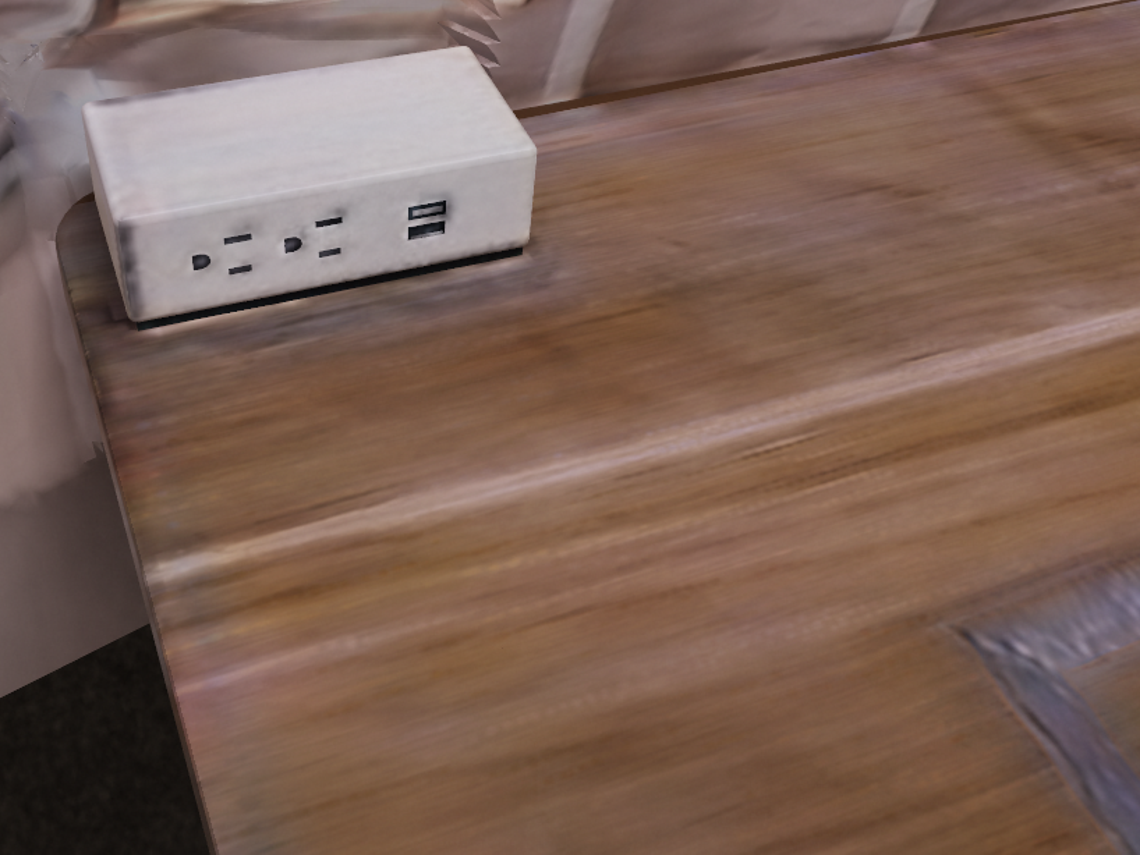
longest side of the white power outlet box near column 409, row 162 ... 142 millimeters.
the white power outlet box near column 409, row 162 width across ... 80 millimeters.
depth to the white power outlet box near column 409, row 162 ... 471 millimeters.
